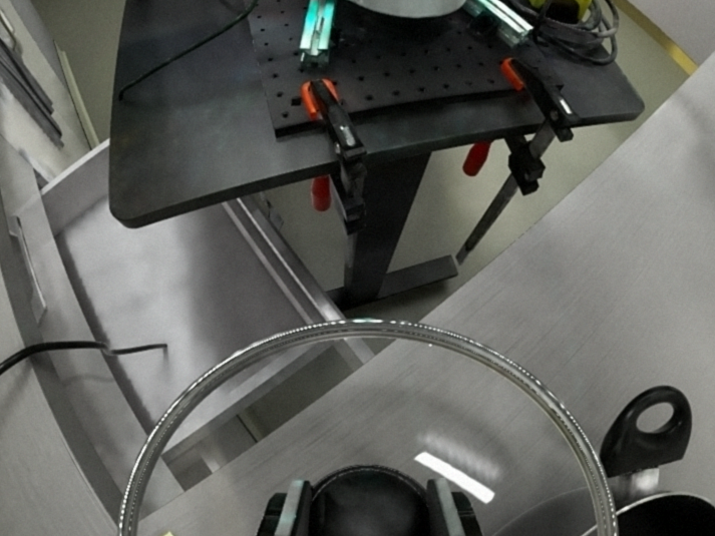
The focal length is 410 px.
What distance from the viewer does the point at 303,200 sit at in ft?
4.443

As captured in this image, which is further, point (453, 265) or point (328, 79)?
point (453, 265)

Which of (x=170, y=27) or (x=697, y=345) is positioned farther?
(x=170, y=27)

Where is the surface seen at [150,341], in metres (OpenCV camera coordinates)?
(-0.369, 0.131, 0.651)

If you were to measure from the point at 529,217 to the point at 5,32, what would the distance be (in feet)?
5.971

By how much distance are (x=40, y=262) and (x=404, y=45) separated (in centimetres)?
54.6

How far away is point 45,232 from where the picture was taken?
518 mm

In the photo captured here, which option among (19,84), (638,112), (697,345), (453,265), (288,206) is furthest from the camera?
(288,206)

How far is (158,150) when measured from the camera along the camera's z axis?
324 mm

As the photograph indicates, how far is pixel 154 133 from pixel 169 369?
45.2 centimetres

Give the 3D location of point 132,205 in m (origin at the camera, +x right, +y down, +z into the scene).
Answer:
(-0.191, -0.053, 0.306)

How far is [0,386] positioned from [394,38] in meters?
0.516

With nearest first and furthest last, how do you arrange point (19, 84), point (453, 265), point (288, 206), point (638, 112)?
point (638, 112) → point (19, 84) → point (453, 265) → point (288, 206)

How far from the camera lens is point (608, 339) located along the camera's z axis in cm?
31.5

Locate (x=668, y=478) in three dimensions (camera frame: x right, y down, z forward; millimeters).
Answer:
(300, 205, 273)

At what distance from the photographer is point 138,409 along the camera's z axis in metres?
0.611

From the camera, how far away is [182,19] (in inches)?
15.12

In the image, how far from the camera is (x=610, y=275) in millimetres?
336

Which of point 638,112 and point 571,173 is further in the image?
point 571,173

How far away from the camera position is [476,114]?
352 millimetres

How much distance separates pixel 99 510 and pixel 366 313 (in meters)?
1.032

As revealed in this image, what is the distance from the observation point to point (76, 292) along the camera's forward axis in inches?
26.25

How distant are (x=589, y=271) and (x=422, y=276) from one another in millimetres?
879
